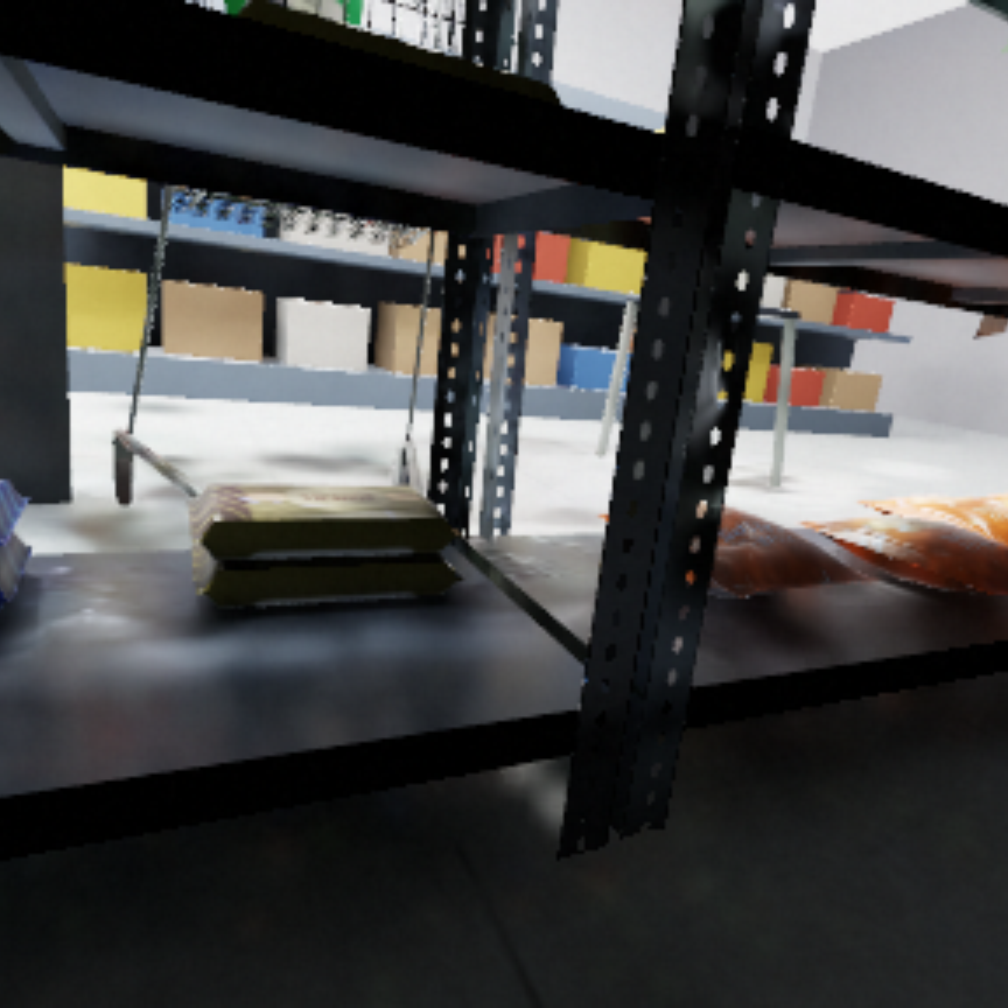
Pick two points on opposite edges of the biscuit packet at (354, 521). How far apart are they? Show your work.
Actual span ≈ 21.1 cm
Edges: (189, 521), (447, 521)
Span in pixels = 447 − 189 = 258 px
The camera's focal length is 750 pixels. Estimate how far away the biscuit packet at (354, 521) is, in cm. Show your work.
Depth = focal length × actual span ÷ span in pixels = 750 × 21.1 ÷ 258 = 61.3 cm
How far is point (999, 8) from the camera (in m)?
1.015
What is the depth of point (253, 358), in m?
2.498
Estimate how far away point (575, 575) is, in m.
0.775
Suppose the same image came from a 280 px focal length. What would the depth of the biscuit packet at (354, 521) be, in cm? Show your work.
Depth = focal length × actual span ÷ span in pixels = 280 × 21.1 ÷ 258 = 22.9 cm
